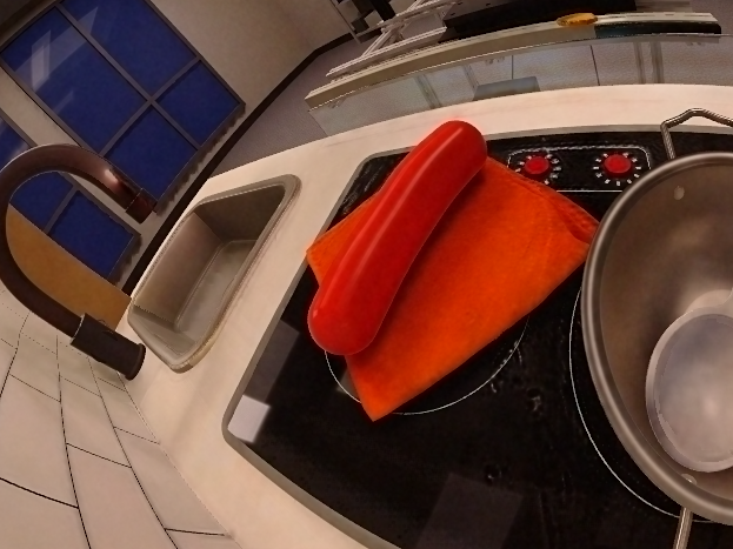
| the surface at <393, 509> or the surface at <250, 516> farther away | the surface at <250, 516> |
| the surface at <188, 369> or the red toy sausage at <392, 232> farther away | the surface at <188, 369> |
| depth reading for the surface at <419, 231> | 5.0 inches |
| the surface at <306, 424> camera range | 5.1 inches |
